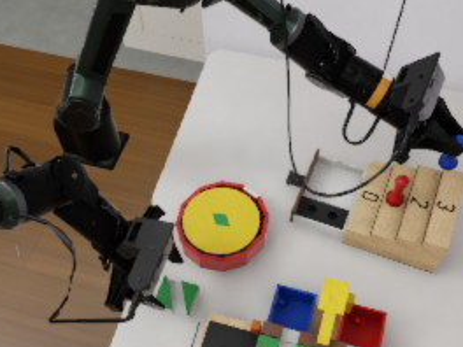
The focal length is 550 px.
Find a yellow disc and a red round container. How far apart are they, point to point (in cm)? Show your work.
Yellow disc: at (216, 209), depth ≈ 90.9 cm
Red round container: at (242, 254), depth ≈ 86.9 cm
Offset in the image plane ≈ 8.6 cm
Depth offset = 90.9 - 86.9 = 4.0 cm
Straight-line distance = √(offset in the image plane² + depth offset²) = √(8.6² + 4.0²) = 9.5 cm
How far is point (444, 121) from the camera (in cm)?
80.1
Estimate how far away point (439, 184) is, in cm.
87.5
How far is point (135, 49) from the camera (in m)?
2.175
